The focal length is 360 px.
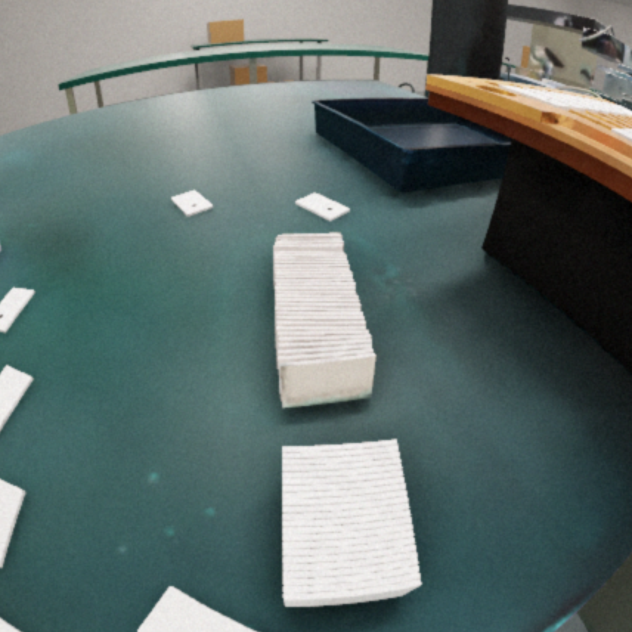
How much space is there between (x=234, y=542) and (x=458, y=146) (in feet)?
0.968

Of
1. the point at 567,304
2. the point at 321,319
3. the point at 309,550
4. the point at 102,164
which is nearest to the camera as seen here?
the point at 309,550

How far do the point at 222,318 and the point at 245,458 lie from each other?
73 millimetres

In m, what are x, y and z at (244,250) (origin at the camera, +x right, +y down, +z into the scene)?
(-0.043, -0.039, 0.208)

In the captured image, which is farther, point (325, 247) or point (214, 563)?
point (325, 247)

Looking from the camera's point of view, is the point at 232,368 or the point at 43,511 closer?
the point at 43,511

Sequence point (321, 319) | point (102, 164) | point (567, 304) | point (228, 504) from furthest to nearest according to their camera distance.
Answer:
point (102, 164) > point (567, 304) > point (321, 319) > point (228, 504)

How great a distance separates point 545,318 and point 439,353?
7.5 cm

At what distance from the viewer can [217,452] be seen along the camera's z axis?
0.399ft

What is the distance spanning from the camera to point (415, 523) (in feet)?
0.346

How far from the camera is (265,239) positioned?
217 millimetres

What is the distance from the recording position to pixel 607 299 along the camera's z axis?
0.469ft

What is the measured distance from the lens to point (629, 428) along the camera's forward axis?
121mm

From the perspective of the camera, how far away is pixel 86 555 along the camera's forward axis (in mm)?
85

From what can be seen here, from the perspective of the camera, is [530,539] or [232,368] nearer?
[530,539]

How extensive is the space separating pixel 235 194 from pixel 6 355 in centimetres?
19.9

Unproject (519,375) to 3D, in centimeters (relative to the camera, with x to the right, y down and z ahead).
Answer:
(9.4, 3.1, 14.8)

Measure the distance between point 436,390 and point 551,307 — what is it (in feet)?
0.325

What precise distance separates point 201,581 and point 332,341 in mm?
97

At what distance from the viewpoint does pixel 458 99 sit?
0.132 m

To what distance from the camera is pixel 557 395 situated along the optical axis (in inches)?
5.47

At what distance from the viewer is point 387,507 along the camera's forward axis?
0.299 feet

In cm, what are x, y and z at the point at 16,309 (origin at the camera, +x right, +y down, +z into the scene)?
(-17.1, 0.4, 15.6)
